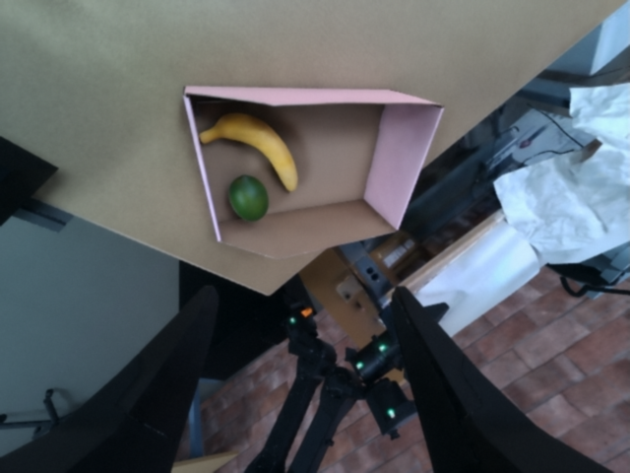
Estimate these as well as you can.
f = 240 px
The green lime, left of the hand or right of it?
left

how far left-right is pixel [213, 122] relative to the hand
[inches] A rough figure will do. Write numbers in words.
five inches left

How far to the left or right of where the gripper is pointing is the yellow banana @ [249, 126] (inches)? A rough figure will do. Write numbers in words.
three inches left

